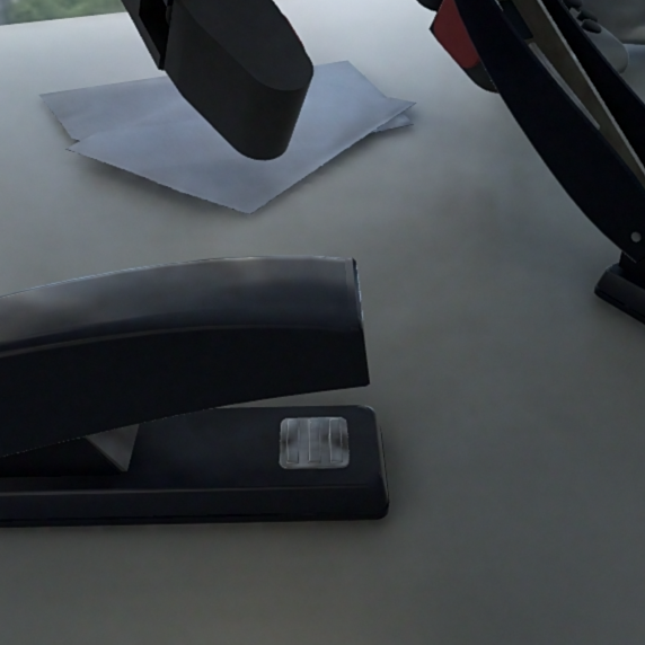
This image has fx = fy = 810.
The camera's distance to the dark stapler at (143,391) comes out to 6.5 inches.
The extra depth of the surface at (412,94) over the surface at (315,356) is 10.5 inches.
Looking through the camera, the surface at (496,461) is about 7.9 inches away.
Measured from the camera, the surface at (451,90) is 17.0 inches away.
